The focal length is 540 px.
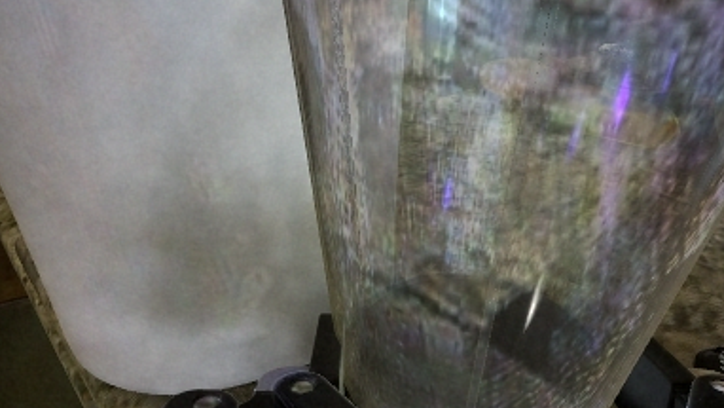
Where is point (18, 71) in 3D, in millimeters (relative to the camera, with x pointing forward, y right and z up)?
(138, -82, 31)

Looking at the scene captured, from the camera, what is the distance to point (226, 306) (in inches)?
6.69

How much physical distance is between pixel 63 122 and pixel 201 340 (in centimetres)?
7.6

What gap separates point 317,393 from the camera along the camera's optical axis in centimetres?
10.6

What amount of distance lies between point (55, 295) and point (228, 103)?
100mm

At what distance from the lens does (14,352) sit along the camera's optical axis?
64.9 cm

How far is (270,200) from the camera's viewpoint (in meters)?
0.157

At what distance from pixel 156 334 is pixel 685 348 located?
194mm

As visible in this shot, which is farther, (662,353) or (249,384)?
(249,384)

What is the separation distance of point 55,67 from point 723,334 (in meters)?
0.243

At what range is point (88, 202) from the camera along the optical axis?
0.498 ft

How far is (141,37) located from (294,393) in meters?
0.086

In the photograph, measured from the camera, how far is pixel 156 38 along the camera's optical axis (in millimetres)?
129

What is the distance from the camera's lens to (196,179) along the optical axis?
147 mm

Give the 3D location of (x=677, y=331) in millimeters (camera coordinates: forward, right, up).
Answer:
(210, 128, -52)

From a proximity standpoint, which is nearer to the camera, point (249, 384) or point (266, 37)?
point (266, 37)

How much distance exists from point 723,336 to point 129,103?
0.225 metres

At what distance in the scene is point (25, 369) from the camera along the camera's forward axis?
62.4 cm

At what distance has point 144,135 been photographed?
14.0 centimetres

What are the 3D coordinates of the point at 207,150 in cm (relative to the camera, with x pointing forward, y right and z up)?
(14.4, -3.9, 1.3)
